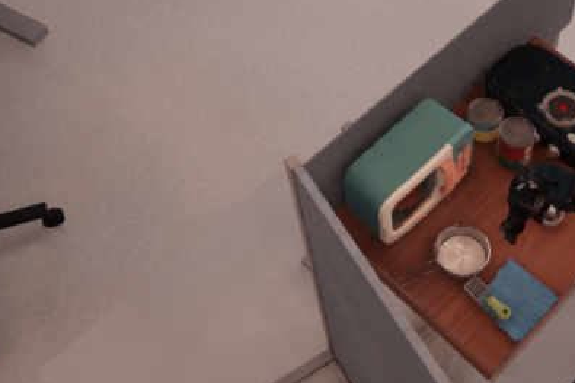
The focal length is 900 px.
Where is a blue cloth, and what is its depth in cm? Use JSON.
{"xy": [526, 290], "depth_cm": 151.8}
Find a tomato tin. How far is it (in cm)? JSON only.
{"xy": [520, 133], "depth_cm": 162.7}
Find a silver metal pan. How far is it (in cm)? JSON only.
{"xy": [454, 245], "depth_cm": 157.7}
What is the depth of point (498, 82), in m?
1.735
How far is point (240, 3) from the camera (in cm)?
286.4
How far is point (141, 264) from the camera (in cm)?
234.2
